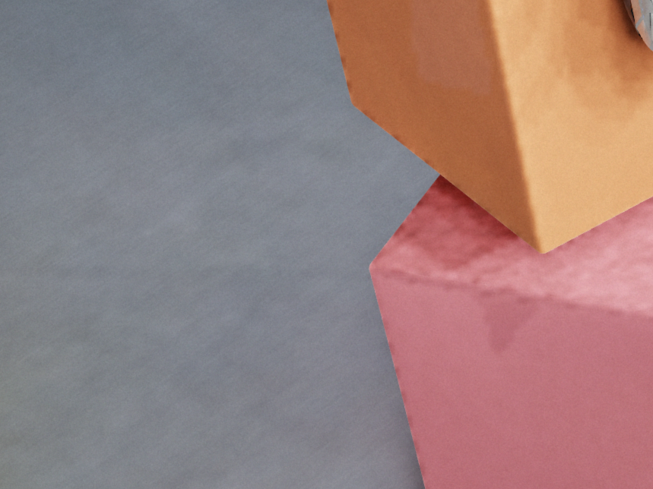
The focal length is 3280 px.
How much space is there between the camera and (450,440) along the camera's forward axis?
560 millimetres

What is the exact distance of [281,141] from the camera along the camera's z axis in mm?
684

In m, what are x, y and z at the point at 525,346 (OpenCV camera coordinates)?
(0.033, 0.017, 0.536)

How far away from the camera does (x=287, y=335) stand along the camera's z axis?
630mm

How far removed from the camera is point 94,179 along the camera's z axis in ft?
2.25

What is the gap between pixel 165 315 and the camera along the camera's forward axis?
64.3cm

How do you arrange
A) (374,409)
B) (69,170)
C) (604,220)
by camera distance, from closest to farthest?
(604,220) < (374,409) < (69,170)

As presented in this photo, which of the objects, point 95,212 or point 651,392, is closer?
point 651,392

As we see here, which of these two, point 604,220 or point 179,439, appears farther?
point 179,439

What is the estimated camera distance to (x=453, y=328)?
54.2 cm

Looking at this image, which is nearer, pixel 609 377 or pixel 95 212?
pixel 609 377

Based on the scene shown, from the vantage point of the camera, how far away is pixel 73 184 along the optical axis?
2.251 feet

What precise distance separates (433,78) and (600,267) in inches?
1.71

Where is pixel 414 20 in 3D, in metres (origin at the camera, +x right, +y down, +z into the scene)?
(0.014, -0.035, 0.508)

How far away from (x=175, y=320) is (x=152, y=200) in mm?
43

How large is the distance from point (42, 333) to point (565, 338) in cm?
14.9

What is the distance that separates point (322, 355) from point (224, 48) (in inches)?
4.59

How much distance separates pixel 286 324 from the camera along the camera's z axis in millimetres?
633

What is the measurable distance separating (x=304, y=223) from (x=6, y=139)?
0.08 m

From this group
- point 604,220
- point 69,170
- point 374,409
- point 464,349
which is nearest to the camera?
point 604,220

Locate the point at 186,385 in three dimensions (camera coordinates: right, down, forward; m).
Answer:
(-0.027, 0.027, 0.623)

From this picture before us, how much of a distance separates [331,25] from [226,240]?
7.8cm

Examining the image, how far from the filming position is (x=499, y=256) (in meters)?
0.54
